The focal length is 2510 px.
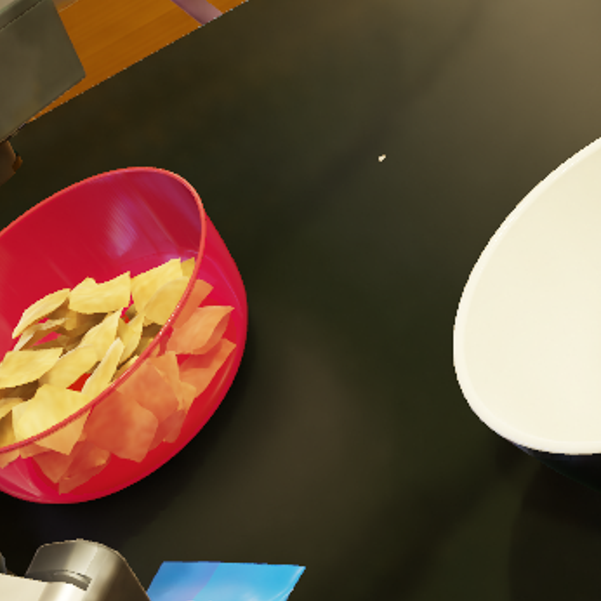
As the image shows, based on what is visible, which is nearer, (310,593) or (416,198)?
(310,593)

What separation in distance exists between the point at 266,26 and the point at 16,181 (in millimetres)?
115

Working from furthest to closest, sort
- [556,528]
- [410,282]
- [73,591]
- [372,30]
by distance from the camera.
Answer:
[372,30] → [410,282] → [556,528] → [73,591]

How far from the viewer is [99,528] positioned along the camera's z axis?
2.577ft

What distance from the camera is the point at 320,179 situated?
84.5 centimetres

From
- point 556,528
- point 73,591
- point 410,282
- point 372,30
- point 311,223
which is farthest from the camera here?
point 372,30

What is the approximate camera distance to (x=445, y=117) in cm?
82.8

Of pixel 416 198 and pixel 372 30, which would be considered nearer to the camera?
pixel 416 198

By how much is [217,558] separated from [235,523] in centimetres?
1.3

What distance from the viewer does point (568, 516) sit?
2.207 ft

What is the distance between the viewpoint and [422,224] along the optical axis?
0.796 metres

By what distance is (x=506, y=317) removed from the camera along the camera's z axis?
65.7cm

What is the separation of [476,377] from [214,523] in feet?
0.488

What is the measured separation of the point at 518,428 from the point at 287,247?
0.715 ft

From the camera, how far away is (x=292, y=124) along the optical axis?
0.877 metres

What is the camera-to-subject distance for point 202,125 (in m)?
0.910

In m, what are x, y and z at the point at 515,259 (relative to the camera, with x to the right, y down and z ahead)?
(0.057, -0.011, 0.661)

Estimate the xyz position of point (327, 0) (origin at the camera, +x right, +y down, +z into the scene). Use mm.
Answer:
(10, -110, 919)

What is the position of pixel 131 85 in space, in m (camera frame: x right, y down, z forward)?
(-0.065, -0.082, 0.959)

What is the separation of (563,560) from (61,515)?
0.202 m

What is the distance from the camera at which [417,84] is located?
2.789 ft

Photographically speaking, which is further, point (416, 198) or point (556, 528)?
point (416, 198)

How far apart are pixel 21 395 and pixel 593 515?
0.223 metres
